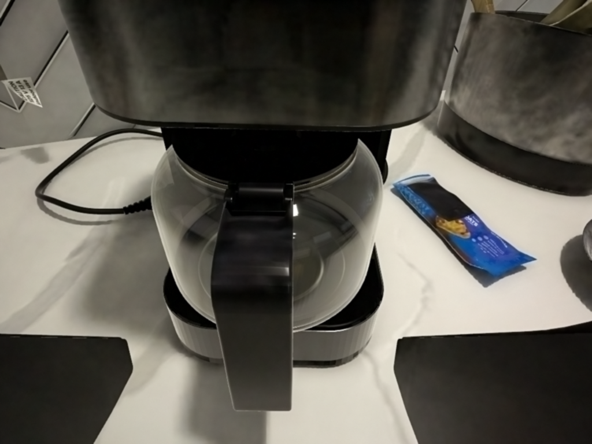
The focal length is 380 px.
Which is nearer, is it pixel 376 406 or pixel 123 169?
pixel 376 406

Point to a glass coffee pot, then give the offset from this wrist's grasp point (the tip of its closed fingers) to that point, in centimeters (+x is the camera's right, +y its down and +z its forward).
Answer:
[239,250], offset (-0.9, -2.8, 1.4)

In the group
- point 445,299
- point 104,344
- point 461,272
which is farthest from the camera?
point 461,272

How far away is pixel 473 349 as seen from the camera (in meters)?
0.062

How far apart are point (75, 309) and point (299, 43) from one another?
260mm

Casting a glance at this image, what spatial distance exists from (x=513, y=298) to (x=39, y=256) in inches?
15.16

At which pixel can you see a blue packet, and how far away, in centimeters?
(446,218), 34.0 centimeters

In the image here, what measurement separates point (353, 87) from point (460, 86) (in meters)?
0.361

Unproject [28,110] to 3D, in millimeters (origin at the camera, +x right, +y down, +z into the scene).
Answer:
(-302, -126, 424)

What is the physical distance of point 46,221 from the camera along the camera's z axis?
1.140 feet

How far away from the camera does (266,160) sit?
166mm

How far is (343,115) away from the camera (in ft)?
0.414

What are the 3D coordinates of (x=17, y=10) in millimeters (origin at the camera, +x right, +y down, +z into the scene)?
(-272, -206, 366)

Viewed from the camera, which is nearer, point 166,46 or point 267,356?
point 166,46

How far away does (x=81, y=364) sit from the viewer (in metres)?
0.083

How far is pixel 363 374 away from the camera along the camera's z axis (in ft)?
0.795

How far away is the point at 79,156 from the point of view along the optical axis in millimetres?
431

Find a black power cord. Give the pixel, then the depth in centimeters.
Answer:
[130,208], 33.8 centimeters

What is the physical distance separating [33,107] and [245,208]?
0.414m

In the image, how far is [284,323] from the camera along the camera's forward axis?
0.399 feet
